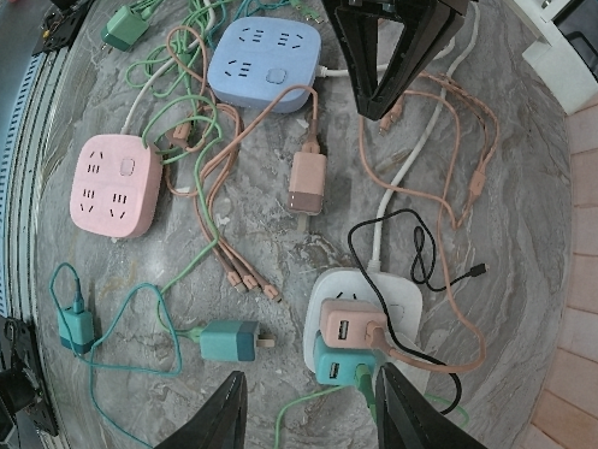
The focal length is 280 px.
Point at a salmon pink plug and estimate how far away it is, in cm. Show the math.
Position in the image: (306, 178)
Edge pixels: (289, 180), (324, 185)
Size in pixels = sqrt((324 - 289)**2 + (185 - 180)**2) = 35 px
Actual size ~ 2.7 cm
Distance = focal length * actual size / size in pixels = 280 * 2.7 / 35 = 21.6 cm
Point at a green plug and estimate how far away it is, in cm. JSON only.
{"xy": [117, 35], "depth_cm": 22.4}
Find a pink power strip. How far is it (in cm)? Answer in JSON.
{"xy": [108, 193], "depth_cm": 22.5}
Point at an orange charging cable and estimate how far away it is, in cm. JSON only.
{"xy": [213, 191], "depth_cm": 25.0}
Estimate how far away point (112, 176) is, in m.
0.226
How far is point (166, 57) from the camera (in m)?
0.257
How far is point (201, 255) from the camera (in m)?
0.245
